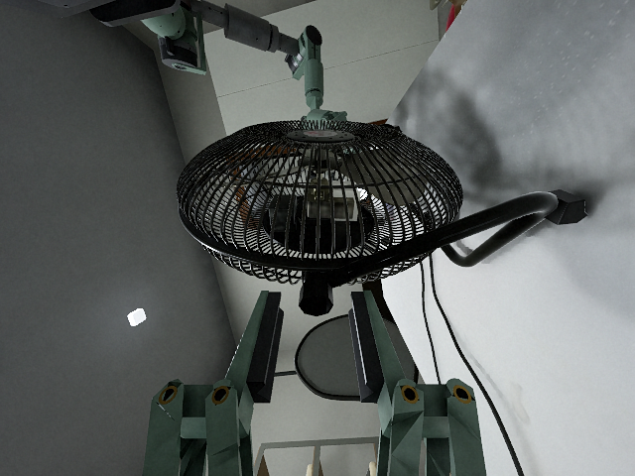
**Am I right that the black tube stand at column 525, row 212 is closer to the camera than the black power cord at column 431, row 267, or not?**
Yes

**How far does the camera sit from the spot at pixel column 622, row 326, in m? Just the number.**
0.113

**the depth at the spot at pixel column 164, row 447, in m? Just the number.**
0.068

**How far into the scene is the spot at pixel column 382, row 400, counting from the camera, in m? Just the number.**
0.092

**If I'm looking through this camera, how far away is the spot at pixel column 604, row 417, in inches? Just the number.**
5.1

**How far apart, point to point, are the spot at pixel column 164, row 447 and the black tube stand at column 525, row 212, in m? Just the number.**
0.184

